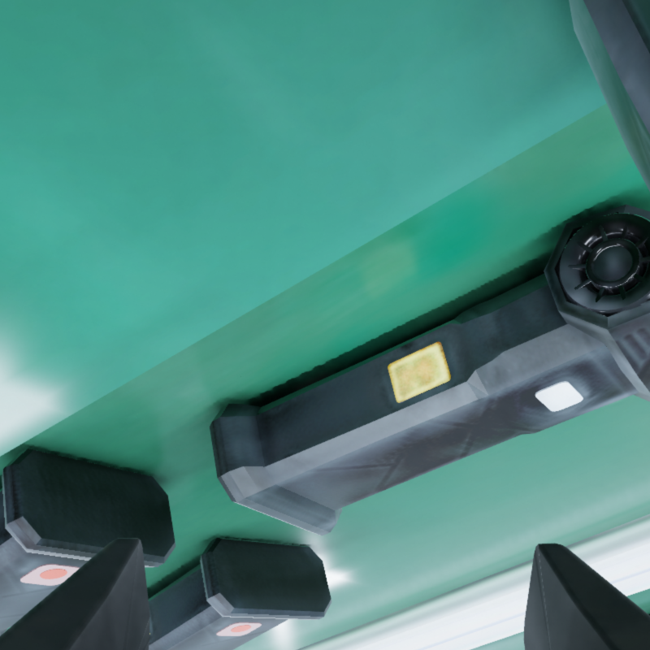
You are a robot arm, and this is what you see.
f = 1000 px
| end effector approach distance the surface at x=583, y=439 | 10 inches |
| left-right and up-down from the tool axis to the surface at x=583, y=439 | right 4 inches, then down 6 inches |
